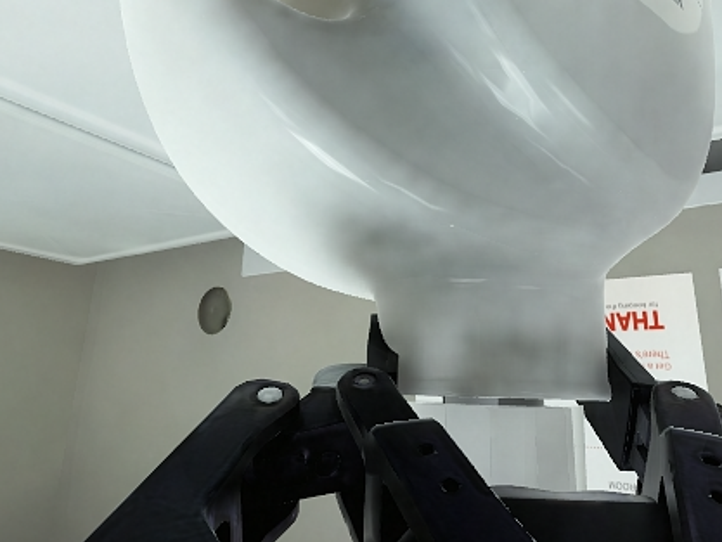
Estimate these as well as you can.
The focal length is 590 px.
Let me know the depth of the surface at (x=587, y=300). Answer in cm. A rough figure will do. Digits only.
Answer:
14
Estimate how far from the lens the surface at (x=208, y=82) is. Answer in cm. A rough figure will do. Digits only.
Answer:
11
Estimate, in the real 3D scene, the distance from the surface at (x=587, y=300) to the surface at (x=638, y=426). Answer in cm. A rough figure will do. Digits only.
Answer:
3
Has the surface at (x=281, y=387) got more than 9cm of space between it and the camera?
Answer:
yes
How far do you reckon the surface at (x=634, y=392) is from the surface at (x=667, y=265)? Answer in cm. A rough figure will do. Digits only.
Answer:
72
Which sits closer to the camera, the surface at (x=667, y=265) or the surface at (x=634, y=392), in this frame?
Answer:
surface at (x=634, y=392)
